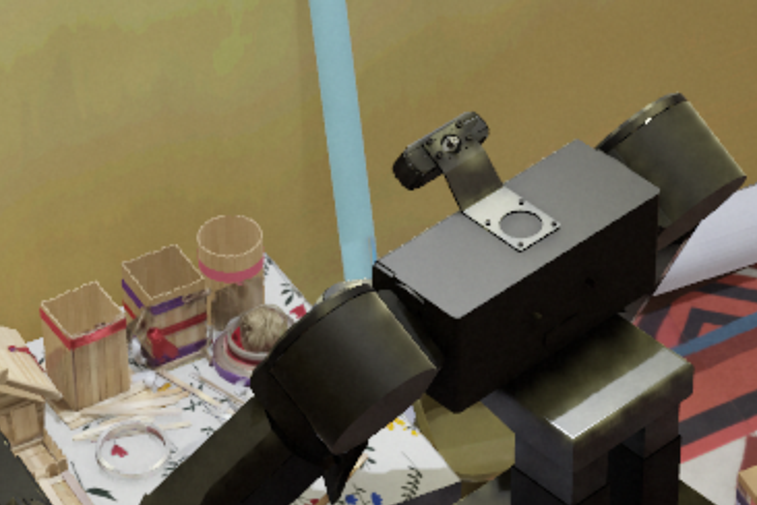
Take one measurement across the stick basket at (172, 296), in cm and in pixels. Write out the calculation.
Real size ≈ 13.1 cm
Edges: (161, 249), (174, 368)
Size in pixels = sqrt((174 - 161)^2 + (368 - 249)^2) = 120 px
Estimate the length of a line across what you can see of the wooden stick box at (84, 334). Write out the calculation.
Real size ≈ 12.6 cm
Edges: (79, 290), (92, 405)
Size in pixels = sqrt((92 - 79)^2 + (405 - 290)^2) = 116 px
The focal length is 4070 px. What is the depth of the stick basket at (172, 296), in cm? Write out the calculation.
Depth = focal length * real size / size in pixels = 4070 * 13.1 / 120 = 444.3 cm
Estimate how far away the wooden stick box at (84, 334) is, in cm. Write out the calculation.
Depth = focal length * real size / size in pixels = 4070 * 12.6 / 116 = 442.1 cm
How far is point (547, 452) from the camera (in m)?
3.702
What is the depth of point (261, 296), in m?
4.512
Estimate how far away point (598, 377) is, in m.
3.722
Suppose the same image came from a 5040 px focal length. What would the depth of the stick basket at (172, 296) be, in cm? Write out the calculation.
Depth = focal length * real size / size in pixels = 5040 * 13.1 / 120 = 550.2 cm
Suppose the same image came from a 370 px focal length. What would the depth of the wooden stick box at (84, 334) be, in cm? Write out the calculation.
Depth = focal length * real size / size in pixels = 370 * 12.6 / 116 = 40.2 cm
